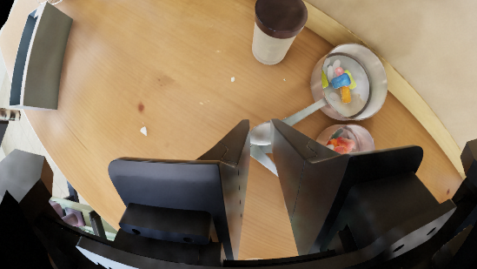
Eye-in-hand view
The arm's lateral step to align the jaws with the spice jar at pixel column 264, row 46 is 0.5 inches right.
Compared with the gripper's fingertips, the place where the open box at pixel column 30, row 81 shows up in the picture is higher.
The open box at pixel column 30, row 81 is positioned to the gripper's left.
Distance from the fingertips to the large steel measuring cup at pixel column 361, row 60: 7.3 inches.
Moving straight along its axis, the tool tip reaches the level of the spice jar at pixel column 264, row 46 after 3.5 inches.
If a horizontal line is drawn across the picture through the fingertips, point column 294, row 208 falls below it.
